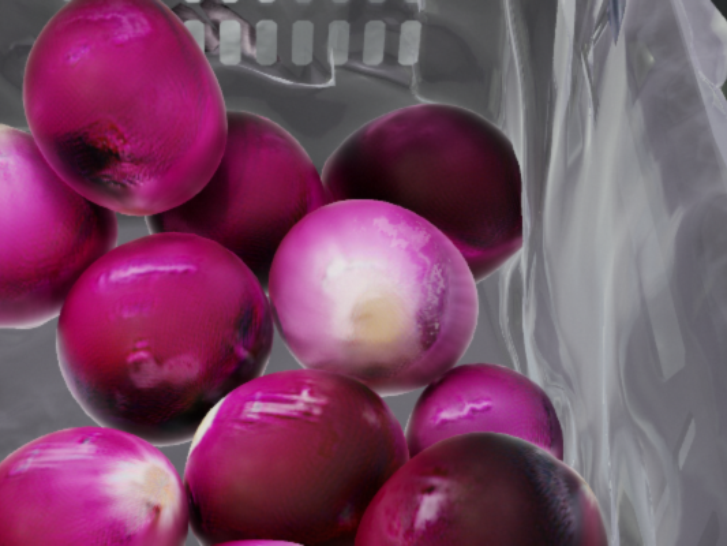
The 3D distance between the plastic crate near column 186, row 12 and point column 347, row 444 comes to 20.0 centimeters.
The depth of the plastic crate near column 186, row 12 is 66.6 centimeters.
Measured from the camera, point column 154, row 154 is 60.8 centimeters away.
